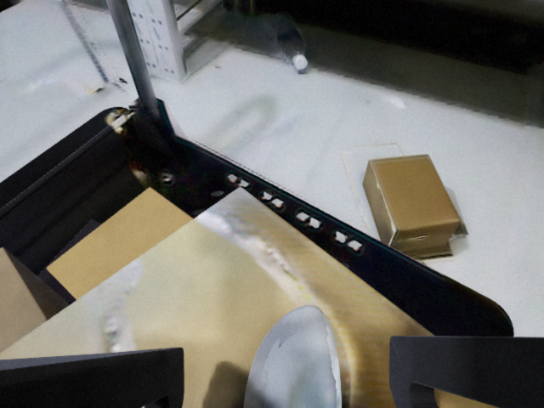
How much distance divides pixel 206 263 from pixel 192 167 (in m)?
0.463

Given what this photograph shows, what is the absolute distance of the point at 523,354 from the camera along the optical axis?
1.98 inches

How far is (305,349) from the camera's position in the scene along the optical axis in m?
0.103

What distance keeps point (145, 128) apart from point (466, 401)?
1.838ft

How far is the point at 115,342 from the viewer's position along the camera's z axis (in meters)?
0.124

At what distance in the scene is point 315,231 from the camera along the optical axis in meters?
0.514

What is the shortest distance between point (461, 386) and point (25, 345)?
0.130 m

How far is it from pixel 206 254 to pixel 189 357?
0.038 metres

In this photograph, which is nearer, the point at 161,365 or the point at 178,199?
the point at 161,365

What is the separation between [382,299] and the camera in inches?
5.23

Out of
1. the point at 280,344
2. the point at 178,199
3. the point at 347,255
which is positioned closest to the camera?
the point at 280,344

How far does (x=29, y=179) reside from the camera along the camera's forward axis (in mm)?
572

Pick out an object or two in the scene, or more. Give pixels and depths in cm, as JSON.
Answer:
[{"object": "shelving rack", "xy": [162, 29], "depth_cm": 80.4}, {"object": "small cardboard box", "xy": [407, 206], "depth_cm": 59.3}]

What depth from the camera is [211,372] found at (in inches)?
4.67

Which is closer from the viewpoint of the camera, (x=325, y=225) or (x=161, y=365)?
(x=161, y=365)

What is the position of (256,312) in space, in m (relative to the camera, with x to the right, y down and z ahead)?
(-0.005, 0.038, 0.130)

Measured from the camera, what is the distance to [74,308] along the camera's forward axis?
131mm

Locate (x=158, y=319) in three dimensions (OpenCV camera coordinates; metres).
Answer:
(-0.039, 0.040, 0.129)
